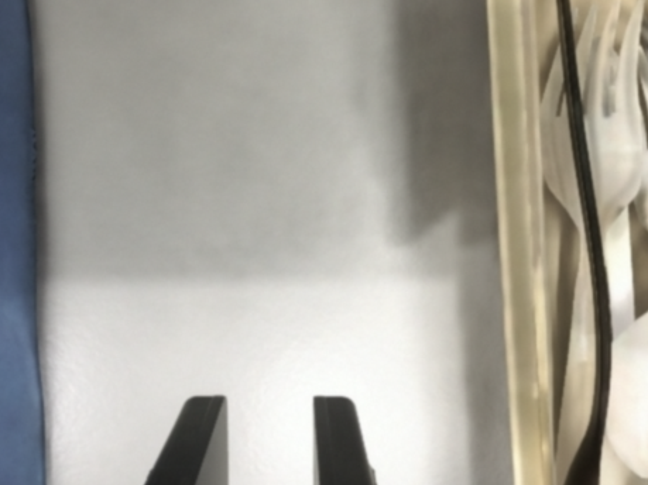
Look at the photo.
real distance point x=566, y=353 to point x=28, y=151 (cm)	15.7
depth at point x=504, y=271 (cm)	13.5
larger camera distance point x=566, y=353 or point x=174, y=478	point x=566, y=353
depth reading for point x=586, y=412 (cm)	17.4
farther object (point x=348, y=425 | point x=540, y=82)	point x=540, y=82
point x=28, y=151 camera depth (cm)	17.0
